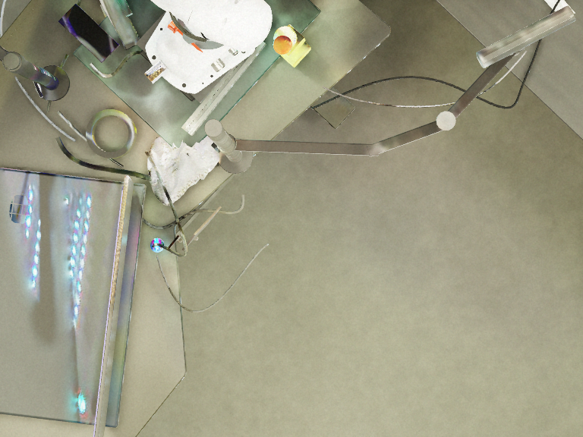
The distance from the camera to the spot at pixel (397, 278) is 14.5 feet.
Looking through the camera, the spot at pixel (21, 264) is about 11.8 feet away.
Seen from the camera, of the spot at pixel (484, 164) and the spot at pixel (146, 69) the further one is the spot at pixel (484, 164).
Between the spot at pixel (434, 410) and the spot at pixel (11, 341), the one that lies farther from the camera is the spot at pixel (434, 410).
